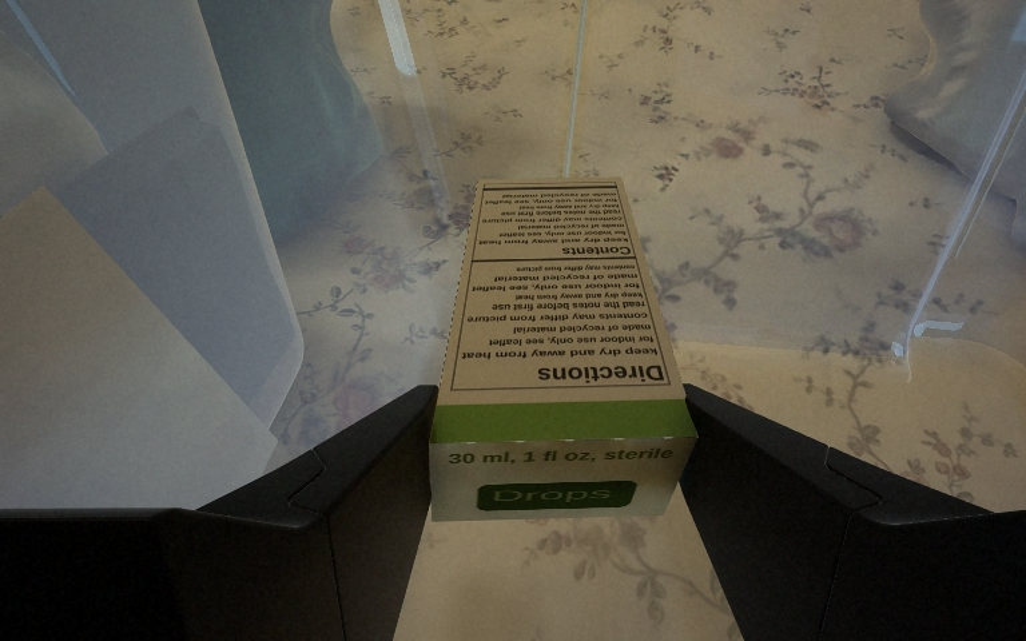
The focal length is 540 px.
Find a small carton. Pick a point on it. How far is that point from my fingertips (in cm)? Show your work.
Where the fingertips would meet: at (547, 409), depth ~ 10.9 cm
Small carton: at (520, 391), depth ~ 9.8 cm
Ahead = object depth - fingertip depth = 9.8 - 10.9 = -1.1 cm
Right of the fingertips ~ -0.6 cm
Down from the fingertips ~ -0.5 cm
Straight-line distance = sqrt(ahead**2 + right**2 + down**2) = sqrt((-1.1)**2 + (-0.6)**2 + (-0.5)**2) = 1.3 cm
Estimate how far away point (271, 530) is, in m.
0.05
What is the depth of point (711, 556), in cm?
8.8
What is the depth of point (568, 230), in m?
0.14
